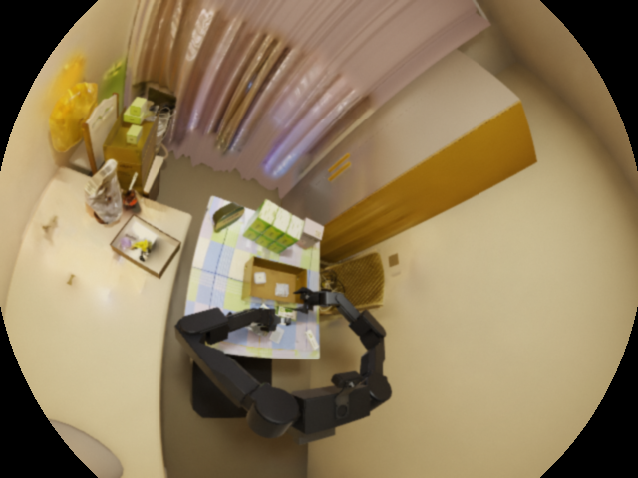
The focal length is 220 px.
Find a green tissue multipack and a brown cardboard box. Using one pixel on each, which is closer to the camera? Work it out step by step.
Green tissue multipack: at (283, 232), depth: about 113.4 cm
Brown cardboard box: at (276, 271), depth: about 130.8 cm
Depths: 113.4 < 130.8
Closer: green tissue multipack
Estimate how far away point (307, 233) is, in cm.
133.1
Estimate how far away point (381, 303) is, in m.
1.50
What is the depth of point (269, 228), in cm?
112.7
